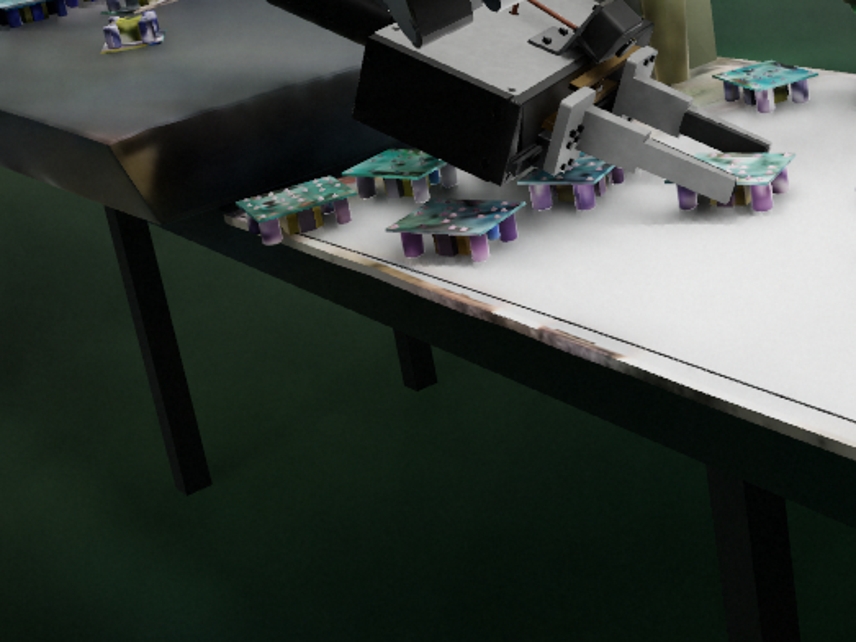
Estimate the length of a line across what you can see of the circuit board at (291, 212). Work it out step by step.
Real size ≈ 6.1 cm
Edges: (247, 225), (354, 195)
Apparent size = sqrt((354 - 247)^2 + (225 - 195)^2) = 111 px
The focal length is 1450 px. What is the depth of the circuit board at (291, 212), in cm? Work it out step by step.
Distance from the camera = focal length * real size / apparent size = 1450 * 6.1 / 111 = 79.7 cm
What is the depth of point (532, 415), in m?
2.217
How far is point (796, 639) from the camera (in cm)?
113.9
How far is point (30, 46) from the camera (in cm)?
105.8
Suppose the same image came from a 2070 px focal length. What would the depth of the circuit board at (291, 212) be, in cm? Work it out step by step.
Distance from the camera = focal length * real size / apparent size = 2070 * 6.1 / 111 = 113.8 cm
